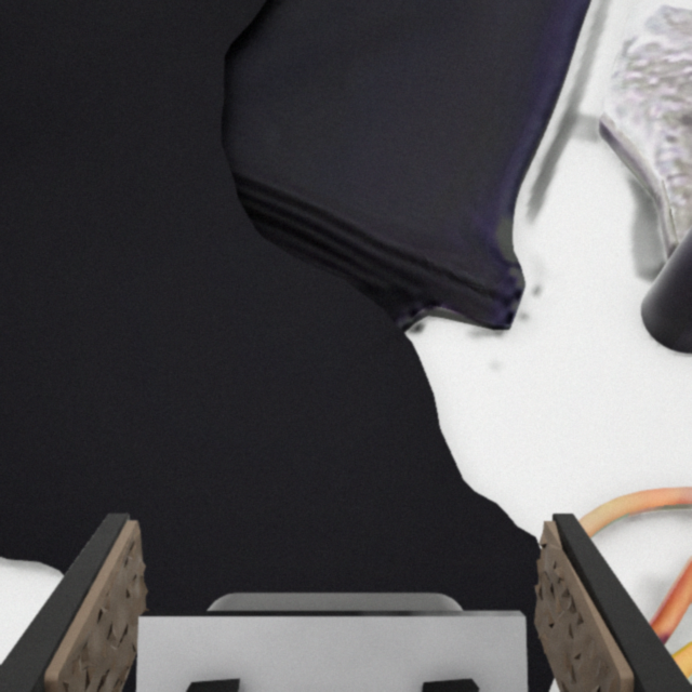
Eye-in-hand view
The lateral and vertical move bringing the gripper in line with point (90, 60) is 132 millimetres to the left and 116 millimetres up.
In the left-right direction, the orange handled scissors seen at (603, 520) is displaced from the claw by 105 millimetres to the right.
The lateral correction needed for point (2, 127) is to the left.
Along the gripper's pointing direction, the orange handled scissors seen at (603, 520) lies ahead of the fingertips by 142 millimetres.
To line the gripper up with point (635, 136), it needs to move 155 millimetres to the right.
The z-distance from the camera to point (635, 136) is 412 millimetres.
The remaining forward travel before the fingers are even with point (2, 127) is 279 millimetres.
